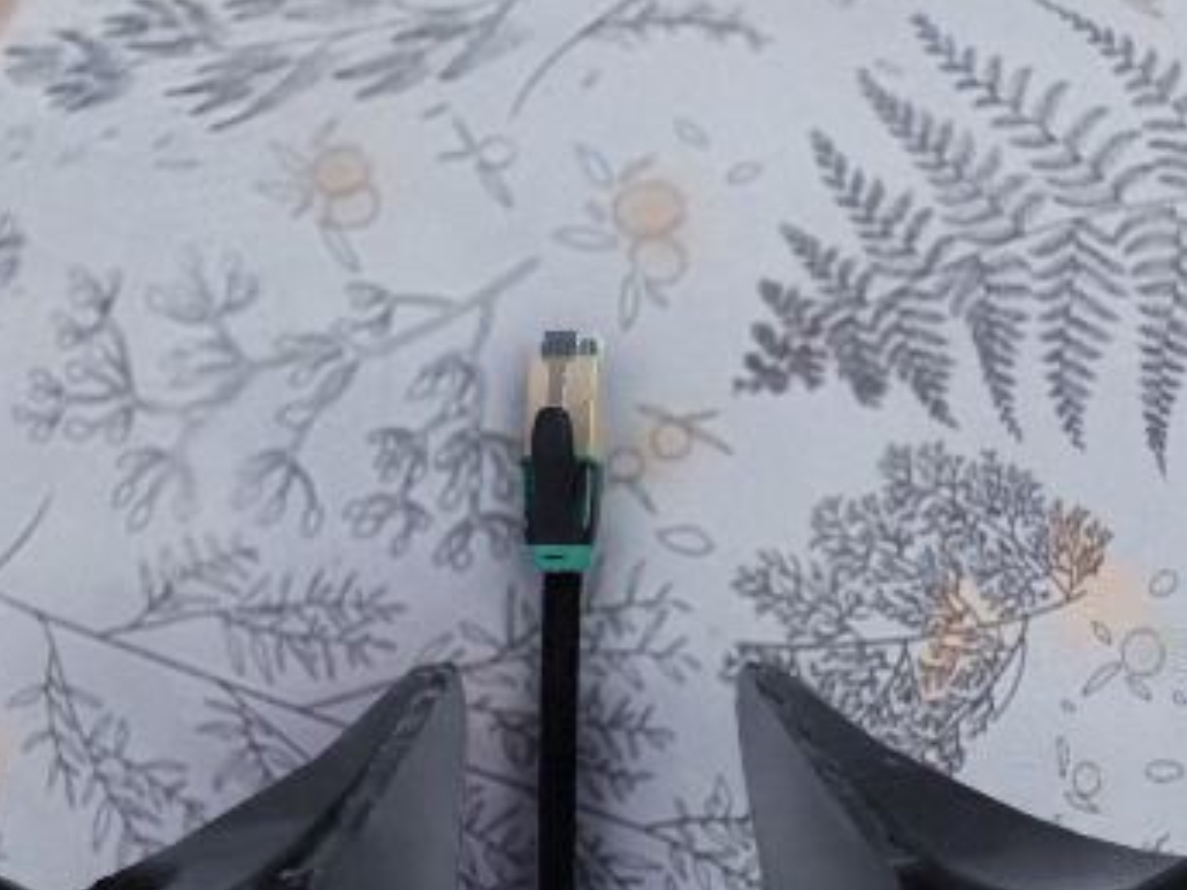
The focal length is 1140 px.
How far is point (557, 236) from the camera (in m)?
0.20
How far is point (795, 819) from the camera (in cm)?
11.6
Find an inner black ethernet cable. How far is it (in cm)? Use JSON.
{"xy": [560, 612], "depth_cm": 18.8}
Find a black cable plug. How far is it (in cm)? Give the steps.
Position in the image: (553, 367)
Endpoints: (562, 328), (562, 569)
Size in pixels = 569 − 328 = 241 px
Physical size ≈ 3.9 cm
Depth = focal length × physical size / size in pixels = 1140 × 3.9 / 241 = 18.4 cm
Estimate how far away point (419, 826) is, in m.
0.12
